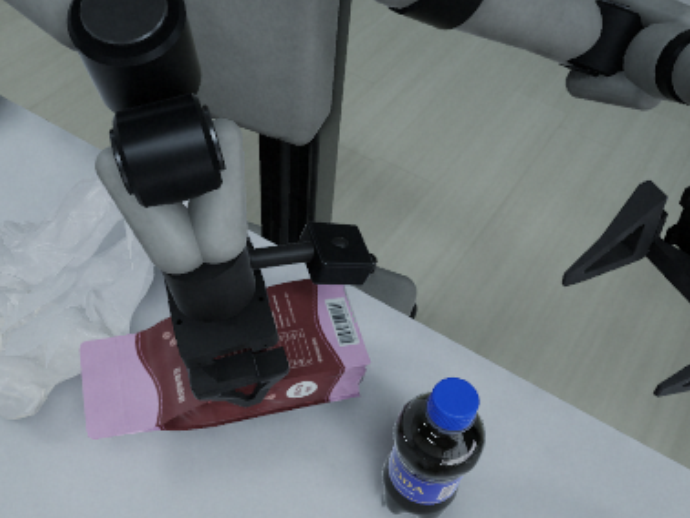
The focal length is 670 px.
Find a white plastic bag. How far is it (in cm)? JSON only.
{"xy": [0, 327], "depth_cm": 57.1}
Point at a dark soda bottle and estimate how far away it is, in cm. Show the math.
Position in the image: (439, 462)
Edges: (394, 443), (463, 476)
Span in pixels = √((463 - 394)² + (476 - 443)²) = 76 px
True span ≈ 5.0 cm
Distance from the camera = focal length · true span / span in pixels = 670 · 5.0 / 76 = 44.1 cm
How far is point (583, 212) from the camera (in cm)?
181.7
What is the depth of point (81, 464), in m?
0.545
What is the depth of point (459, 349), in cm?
63.0
